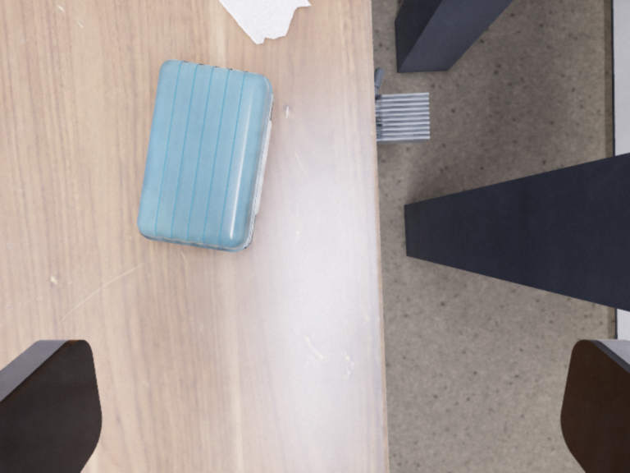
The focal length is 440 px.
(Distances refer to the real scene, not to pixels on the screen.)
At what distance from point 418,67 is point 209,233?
1.049 metres

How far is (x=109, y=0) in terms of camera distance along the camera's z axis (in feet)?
1.036

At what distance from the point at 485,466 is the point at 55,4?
4.535 ft

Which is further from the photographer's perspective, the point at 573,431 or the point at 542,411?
the point at 542,411

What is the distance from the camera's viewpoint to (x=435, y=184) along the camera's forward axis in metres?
1.201

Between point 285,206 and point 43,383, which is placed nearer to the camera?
point 43,383

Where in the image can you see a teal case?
(178, 190)

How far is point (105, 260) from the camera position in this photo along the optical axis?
0.319 metres

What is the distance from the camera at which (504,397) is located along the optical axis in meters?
1.218

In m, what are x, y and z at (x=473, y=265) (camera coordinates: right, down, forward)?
(0.267, 0.049, 0.734)

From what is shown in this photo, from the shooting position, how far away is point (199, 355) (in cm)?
32.2

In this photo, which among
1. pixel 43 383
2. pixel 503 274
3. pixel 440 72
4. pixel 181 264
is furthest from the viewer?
pixel 440 72

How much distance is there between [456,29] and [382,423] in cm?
88.6

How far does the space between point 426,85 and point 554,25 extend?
1.293ft

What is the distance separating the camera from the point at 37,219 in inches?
12.47

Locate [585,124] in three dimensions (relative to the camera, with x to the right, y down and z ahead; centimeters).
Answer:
(75.2, -31.1, 121.3)

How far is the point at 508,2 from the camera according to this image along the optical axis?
83.6 cm

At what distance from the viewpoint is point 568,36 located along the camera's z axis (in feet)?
3.961
